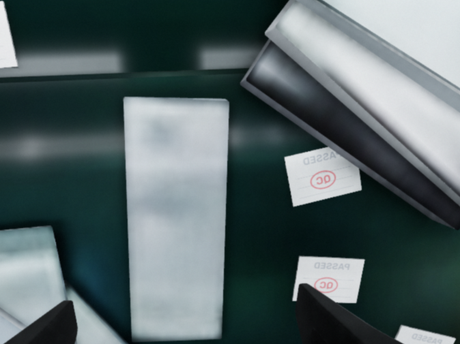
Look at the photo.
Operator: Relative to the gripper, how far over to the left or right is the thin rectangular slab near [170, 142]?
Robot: 10 millimetres to the left
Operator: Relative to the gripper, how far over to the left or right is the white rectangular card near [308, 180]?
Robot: 75 millimetres to the right
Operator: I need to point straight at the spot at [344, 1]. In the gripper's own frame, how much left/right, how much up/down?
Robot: 72 millimetres to the right, 104 millimetres up
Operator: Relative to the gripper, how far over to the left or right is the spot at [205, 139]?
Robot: 10 millimetres to the right
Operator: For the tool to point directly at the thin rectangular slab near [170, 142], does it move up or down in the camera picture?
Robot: up
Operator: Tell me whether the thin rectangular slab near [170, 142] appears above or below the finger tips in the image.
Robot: above
